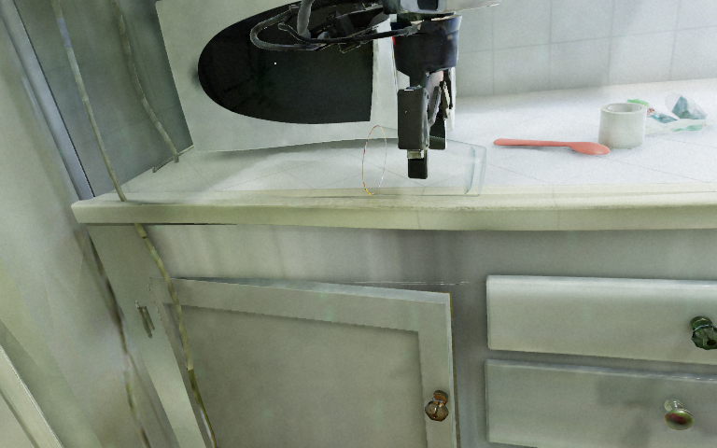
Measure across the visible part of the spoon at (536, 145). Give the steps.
Actual size: about 15.3 cm
Endpoints: (494, 144), (609, 149)
Size in pixels = sqrt((609 - 494)^2 + (149 - 144)^2) = 115 px
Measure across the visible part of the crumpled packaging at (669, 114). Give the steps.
Actual size: about 5.2 cm
Endpoints: (668, 94), (670, 132)
Size in pixels = sqrt((670 - 668)^2 + (132 - 94)^2) = 38 px
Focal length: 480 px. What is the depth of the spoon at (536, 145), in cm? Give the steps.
Depth = focal length * actual size / size in pixels = 480 * 15.3 / 115 = 63.9 cm
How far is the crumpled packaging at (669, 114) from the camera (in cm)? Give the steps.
Depth = focal length * actual size / size in pixels = 480 * 5.2 / 38 = 65.7 cm
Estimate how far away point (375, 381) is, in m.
0.69
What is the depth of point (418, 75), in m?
0.49
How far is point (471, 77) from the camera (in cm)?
101.5
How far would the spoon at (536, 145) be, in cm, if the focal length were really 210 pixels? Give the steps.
Depth = focal length * actual size / size in pixels = 210 * 15.3 / 115 = 27.9 cm
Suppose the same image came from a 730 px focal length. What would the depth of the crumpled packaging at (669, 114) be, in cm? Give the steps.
Depth = focal length * actual size / size in pixels = 730 * 5.2 / 38 = 99.9 cm
